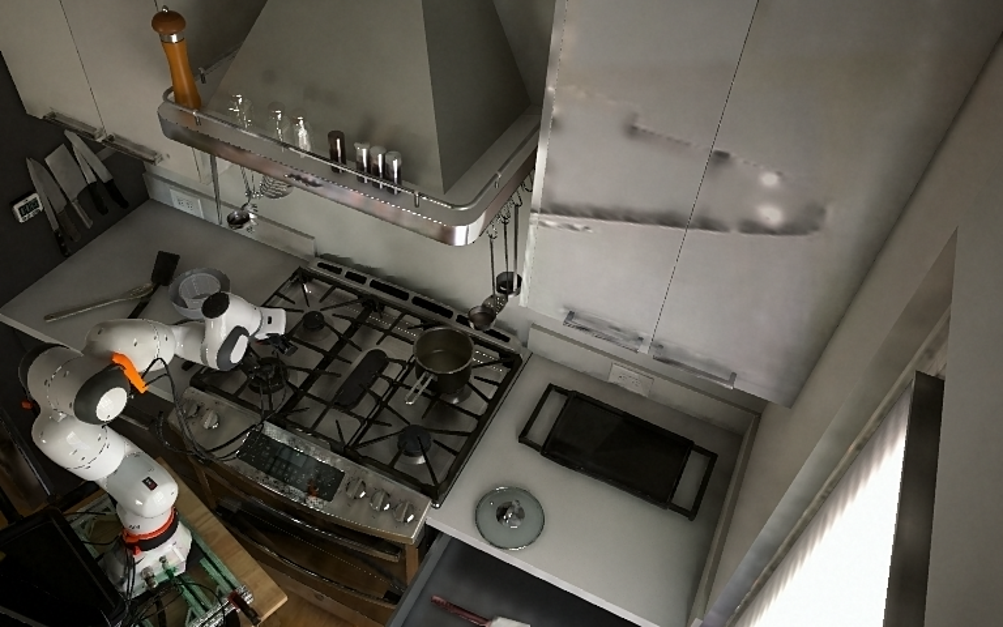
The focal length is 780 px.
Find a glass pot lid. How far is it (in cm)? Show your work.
Location: (520, 514)
Endpoints: (475, 517), (544, 517)
Apparent size = 544 - 475 = 69 px
Real size ≈ 17.3 cm
Distance = focal length × real size / apparent size = 780 × 17.3 / 69 = 195.6 cm
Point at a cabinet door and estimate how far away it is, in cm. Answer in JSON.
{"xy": [735, 303], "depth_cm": 151.6}
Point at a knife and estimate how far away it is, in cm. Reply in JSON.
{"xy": [106, 179], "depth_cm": 248.9}
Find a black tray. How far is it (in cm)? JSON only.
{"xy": [589, 442], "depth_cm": 213.3}
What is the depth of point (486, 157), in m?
1.650
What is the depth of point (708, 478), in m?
2.060
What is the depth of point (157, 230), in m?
2.604
